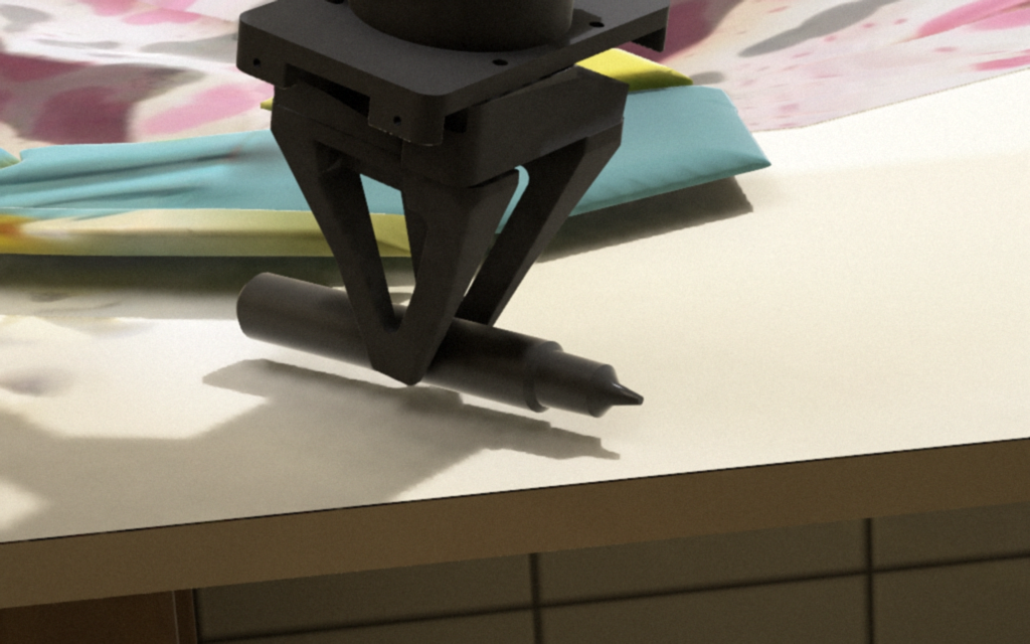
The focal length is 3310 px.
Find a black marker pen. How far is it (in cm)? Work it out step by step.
Position in the image: (473, 355)
Edge pixels: (527, 410), (545, 339)
Apparent size = √((545 − 527)² + (410 − 339)²) = 73 px
Actual size ≈ 1.9 cm
Distance = focal length × actual size ÷ apparent size = 3310 × 1.9 ÷ 73 = 86.2 cm
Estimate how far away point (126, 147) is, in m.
1.05
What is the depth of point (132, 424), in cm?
88.0
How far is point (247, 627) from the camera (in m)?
2.46
